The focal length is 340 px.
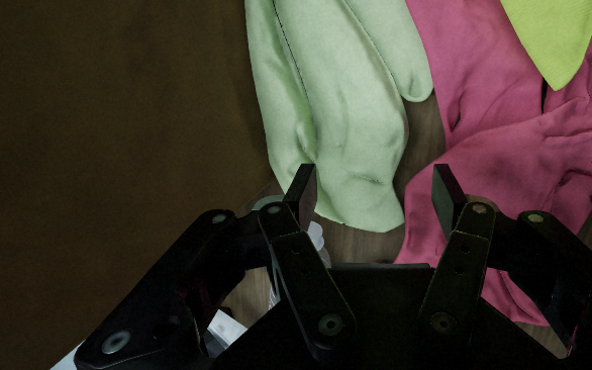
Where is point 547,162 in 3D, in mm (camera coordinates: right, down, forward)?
(165, -14, 195)

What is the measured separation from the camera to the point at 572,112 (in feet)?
0.593

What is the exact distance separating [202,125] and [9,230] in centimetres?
11.3

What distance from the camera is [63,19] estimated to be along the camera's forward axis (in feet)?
0.546

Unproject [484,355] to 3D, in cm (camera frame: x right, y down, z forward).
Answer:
(4.4, 3.8, 7.6)

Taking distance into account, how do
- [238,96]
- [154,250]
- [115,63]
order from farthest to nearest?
[238,96] > [154,250] > [115,63]

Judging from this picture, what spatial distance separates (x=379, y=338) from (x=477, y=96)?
188 millimetres

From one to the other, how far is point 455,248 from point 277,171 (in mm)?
242

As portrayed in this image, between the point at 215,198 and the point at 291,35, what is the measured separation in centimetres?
14.1

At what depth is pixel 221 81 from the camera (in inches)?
10.16

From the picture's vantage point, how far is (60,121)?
17.9 centimetres

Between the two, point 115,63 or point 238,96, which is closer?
point 115,63

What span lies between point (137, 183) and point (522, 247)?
0.204 m

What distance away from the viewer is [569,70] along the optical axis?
0.157m

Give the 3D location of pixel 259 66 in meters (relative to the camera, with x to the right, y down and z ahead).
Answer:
(-0.026, -0.096, 0.271)

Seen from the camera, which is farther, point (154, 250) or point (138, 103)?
point (154, 250)

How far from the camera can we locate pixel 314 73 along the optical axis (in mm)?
263

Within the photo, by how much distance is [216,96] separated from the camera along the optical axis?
0.846 feet

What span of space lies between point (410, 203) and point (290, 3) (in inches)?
7.17

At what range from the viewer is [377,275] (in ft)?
0.333

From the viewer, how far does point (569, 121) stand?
183 mm

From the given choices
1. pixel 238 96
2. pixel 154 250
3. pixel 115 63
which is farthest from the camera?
pixel 238 96
